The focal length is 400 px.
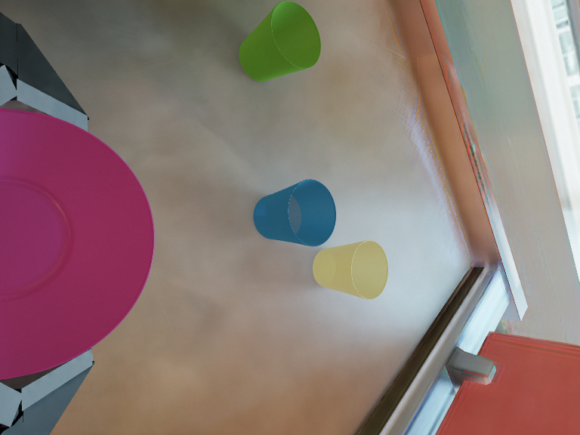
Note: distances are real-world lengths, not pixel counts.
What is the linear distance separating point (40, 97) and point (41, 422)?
9.5 cm

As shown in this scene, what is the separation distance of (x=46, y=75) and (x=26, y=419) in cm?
10.0

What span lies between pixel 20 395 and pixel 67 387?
0.02 metres

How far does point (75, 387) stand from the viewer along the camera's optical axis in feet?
0.43

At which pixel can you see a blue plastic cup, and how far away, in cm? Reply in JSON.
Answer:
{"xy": [295, 215], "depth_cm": 51.7}

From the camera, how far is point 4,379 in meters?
0.11

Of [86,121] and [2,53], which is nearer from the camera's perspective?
[2,53]

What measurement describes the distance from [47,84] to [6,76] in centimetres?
1.9

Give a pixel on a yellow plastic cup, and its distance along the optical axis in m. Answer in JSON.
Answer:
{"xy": [339, 273], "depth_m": 0.518}

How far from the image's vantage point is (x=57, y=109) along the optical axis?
12.7 centimetres

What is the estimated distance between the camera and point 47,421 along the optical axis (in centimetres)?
11.8

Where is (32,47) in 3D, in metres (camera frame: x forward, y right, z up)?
(0.116, -0.076, 0.050)

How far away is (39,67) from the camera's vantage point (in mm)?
120

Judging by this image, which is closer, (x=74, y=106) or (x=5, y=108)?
(x=5, y=108)

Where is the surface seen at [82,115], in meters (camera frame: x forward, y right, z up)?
(0.142, -0.074, 0.037)

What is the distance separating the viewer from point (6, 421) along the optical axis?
0.10m

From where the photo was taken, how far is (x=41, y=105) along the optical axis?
119mm

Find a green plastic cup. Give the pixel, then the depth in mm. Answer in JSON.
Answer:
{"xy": [288, 38], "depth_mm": 515}

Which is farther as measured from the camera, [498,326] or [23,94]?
[498,326]

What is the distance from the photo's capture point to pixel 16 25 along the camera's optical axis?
0.11 meters
